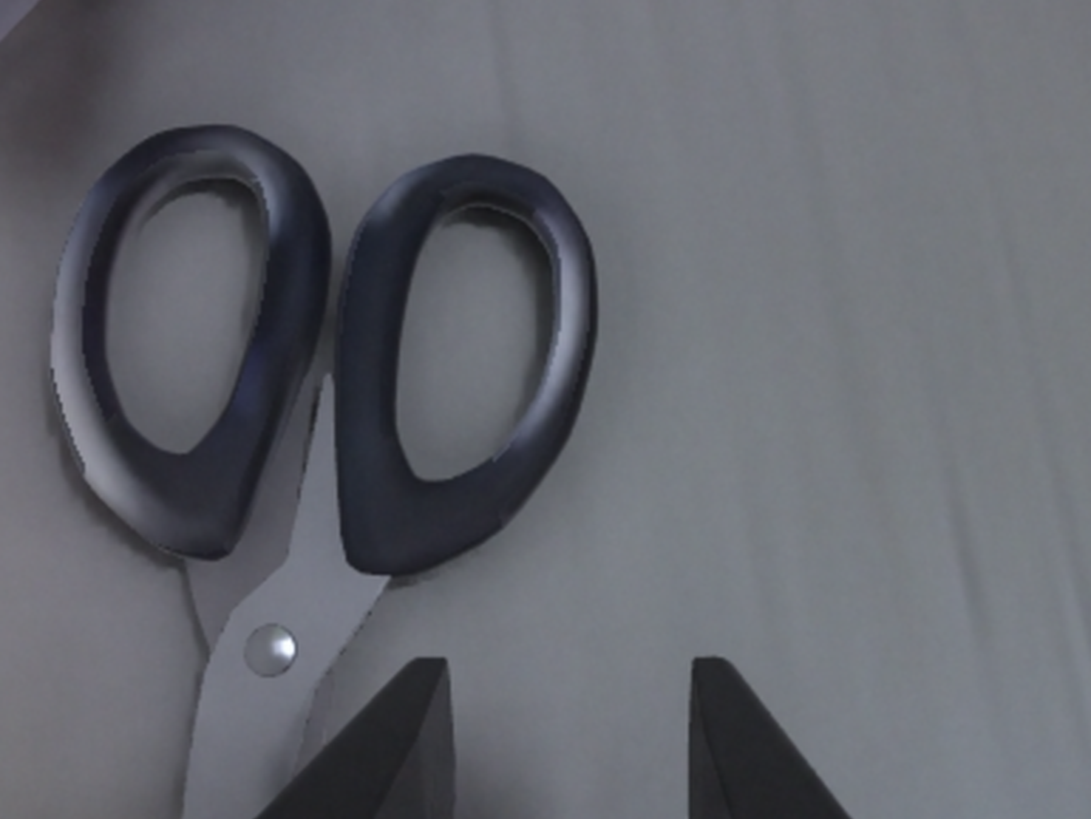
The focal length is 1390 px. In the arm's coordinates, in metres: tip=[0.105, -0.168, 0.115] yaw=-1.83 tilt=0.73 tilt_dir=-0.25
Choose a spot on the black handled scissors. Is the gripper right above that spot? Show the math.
Black handled scissors: pixel (281, 539)
Spot straight below the gripper: (585, 713)
Error right in the image ~ -0.035 m
Error up in the image ~ 0.020 m
Image right, in the arm's axes = (cos(yaw), sin(yaw)) = (cos(-1.83), sin(-1.83)) = (-0.256, -0.967)
Image up, in the arm's axes = (-sin(yaw), cos(yaw)) = (0.967, -0.256)
Move = error right * image right + error up * image up = -0.035 * (-0.256, -0.967) + 0.020 * (0.967, -0.256) = (0.028, 0.029) m
Target = tip + move = (0.105, -0.168) + (0.028, 0.029) = (0.133, -0.139) m
Distance to move = sqrt(0.028**2 + 0.029**2) = 0.040 m
Lined up (within 0.02 m)? 0.040 >= 0.02, so no
